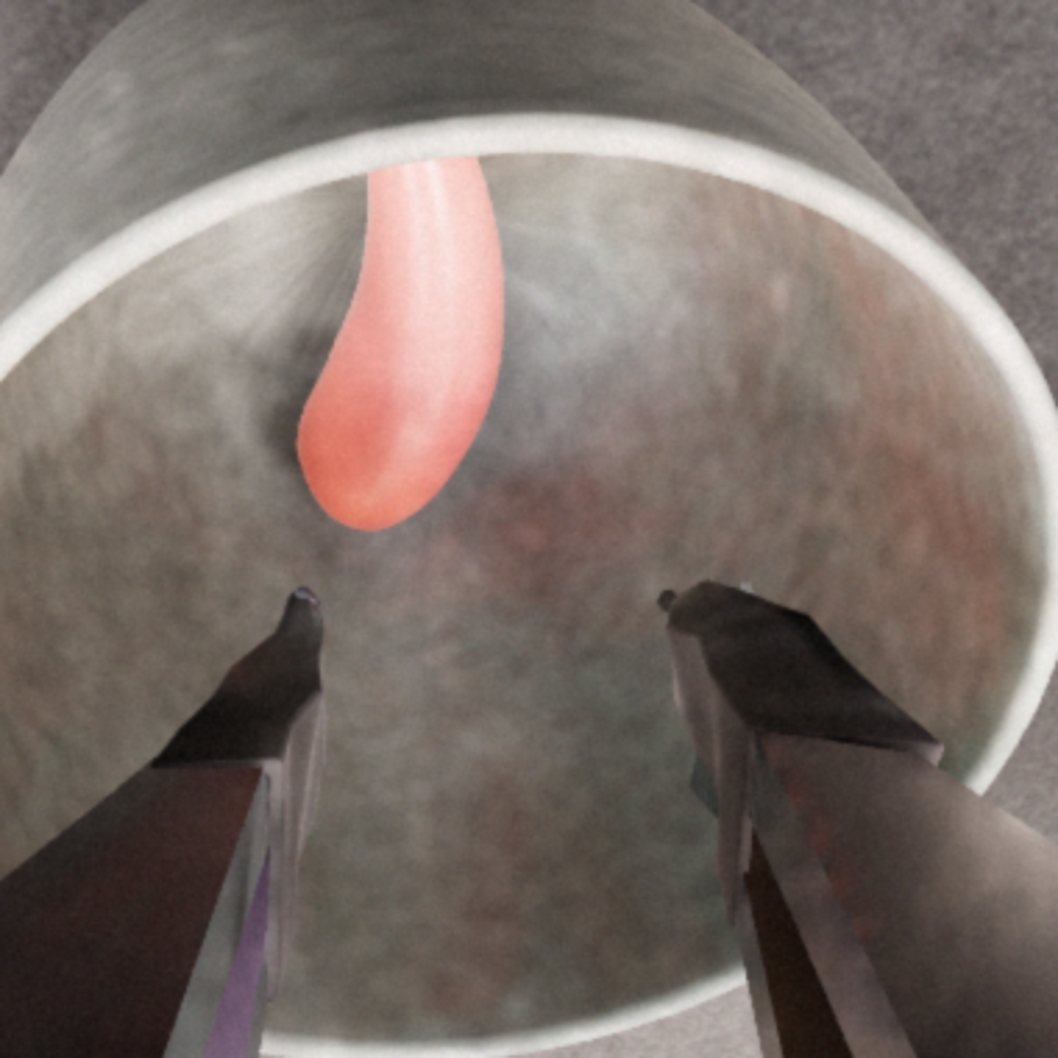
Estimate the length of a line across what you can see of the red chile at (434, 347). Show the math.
Physical size: about 1.9 cm
Edge pixels: (344, 323), (498, 365)
Size in the image = sqrt((498 - 344)^2 + (365 - 323)^2) = 160 px
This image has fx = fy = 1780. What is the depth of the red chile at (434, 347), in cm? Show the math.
Distance from the camera = focal length * physical size / size in the image = 1780 * 1.9 / 160 = 21.1 cm
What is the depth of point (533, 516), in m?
0.23
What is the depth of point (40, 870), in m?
0.12
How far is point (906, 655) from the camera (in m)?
0.18
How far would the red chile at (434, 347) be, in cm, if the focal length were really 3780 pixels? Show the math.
Distance from the camera = focal length * physical size / size in the image = 3780 * 1.9 / 160 = 44.9 cm
